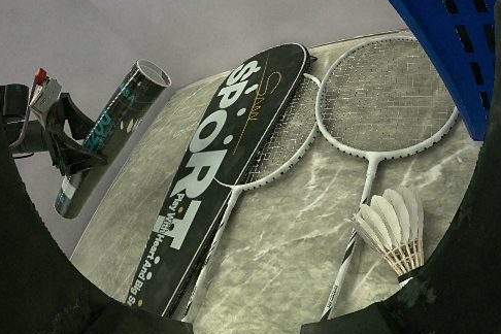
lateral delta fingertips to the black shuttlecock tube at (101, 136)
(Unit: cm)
left by 24.2 centimeters
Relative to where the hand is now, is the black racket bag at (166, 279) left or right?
left
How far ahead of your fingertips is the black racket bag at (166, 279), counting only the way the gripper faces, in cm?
approx. 22.5 centimeters
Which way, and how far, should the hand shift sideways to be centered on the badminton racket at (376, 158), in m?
right by 0.135 meters
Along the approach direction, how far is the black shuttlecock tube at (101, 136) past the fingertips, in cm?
approx. 32.7 centimeters
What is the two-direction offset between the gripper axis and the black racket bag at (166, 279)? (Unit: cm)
left by 10.7 centimeters, then down by 12.3 centimeters
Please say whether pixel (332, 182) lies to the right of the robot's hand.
yes
